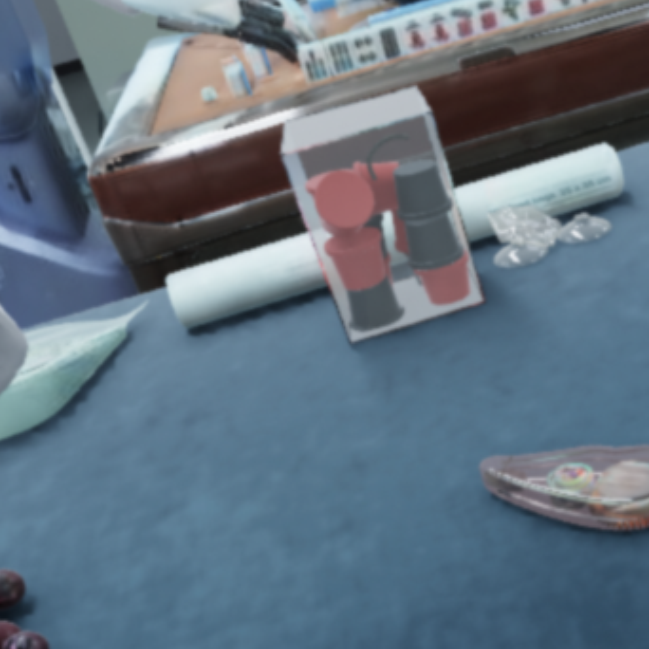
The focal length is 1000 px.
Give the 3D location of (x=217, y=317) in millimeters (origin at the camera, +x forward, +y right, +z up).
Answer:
(682, -69, 3)

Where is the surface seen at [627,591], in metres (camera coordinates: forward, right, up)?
(0.343, 0.108, -0.096)

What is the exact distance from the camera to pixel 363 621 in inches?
14.75

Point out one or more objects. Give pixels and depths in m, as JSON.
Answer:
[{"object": "white roll", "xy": [213, 289], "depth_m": 0.668}, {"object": "correction tape", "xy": [613, 498], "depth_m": 0.369}]

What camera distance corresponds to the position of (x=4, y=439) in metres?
0.619

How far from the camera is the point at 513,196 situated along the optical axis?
661 millimetres

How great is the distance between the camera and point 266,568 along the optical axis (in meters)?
0.424

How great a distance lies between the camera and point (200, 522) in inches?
18.60

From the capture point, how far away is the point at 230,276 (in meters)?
0.669

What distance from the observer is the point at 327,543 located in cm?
42.7

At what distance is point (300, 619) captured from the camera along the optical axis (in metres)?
0.387
